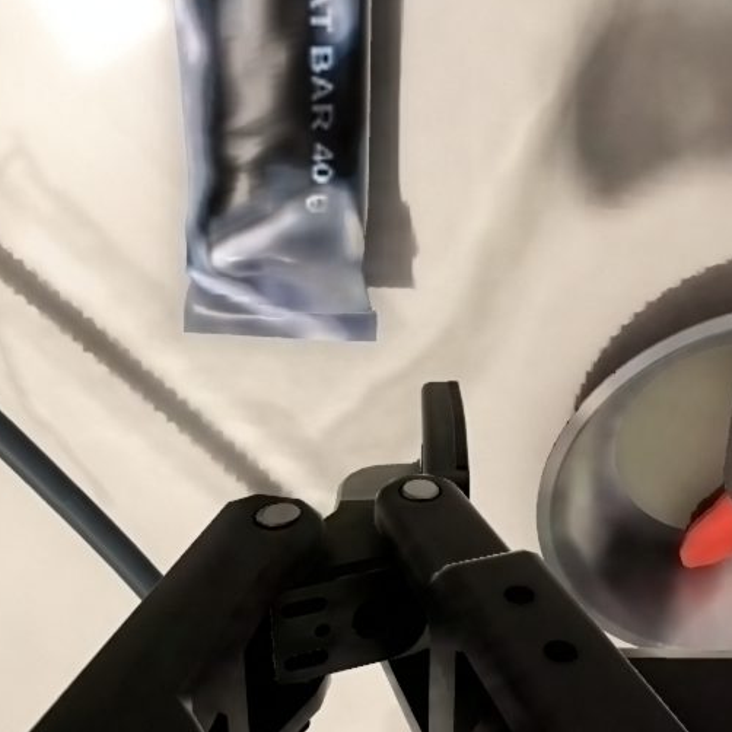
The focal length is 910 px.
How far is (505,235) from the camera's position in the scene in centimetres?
25.3

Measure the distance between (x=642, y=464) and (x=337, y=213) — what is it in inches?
5.35

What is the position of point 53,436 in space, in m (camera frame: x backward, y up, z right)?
(-0.297, -0.022, -0.099)

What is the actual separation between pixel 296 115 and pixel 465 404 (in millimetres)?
112

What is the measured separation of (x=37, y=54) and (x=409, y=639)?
18.4 centimetres

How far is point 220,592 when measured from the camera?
10.1 centimetres

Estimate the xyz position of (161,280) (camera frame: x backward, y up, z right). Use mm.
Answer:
(-266, 25, -59)

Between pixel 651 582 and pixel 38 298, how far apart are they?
0.211 meters

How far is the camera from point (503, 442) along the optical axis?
29.0cm

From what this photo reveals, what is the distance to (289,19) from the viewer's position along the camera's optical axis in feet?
0.652

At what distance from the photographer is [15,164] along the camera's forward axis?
0.250m

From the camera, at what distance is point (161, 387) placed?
285 mm

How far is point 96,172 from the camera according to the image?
0.250m

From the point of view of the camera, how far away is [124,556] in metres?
0.253

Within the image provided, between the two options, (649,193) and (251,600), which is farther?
(649,193)

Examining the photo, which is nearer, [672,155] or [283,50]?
[283,50]

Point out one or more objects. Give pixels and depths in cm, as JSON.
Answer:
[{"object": "dark blue-grey cable", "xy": [133, 560], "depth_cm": 25.4}]

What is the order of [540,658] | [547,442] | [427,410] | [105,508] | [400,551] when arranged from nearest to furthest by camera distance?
[540,658]
[400,551]
[427,410]
[547,442]
[105,508]
